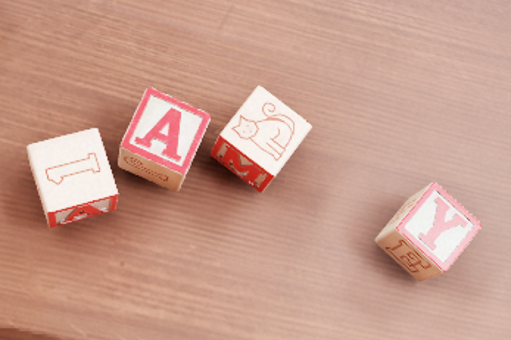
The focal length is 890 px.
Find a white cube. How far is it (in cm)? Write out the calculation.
Location: (264, 118)
Opposite edges: (232, 118), (287, 159)
Size in pixels = sqrt((287 - 232)^2 + (159 - 118)^2) = 69 px
Real size: about 2.9 cm
Depth = focal length * real size / size in pixels = 890 * 2.9 / 69 = 37.4 cm
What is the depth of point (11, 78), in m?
0.394
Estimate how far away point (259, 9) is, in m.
0.426
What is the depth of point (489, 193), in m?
0.432
